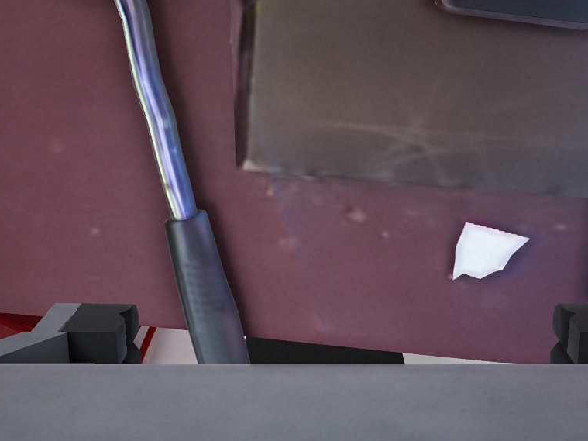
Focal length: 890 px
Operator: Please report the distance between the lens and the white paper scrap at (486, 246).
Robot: Maybe 16.2 in.
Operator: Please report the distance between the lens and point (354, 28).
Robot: Maybe 15.2 in.
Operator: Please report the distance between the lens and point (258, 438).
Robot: Maybe 3.8 in.
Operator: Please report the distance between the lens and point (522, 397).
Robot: Maybe 4.1 in.
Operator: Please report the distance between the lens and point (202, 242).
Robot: Maybe 15.8 in.
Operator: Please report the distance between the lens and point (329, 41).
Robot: Maybe 15.3 in.
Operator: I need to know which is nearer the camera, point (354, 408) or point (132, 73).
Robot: Point (354, 408) is closest.
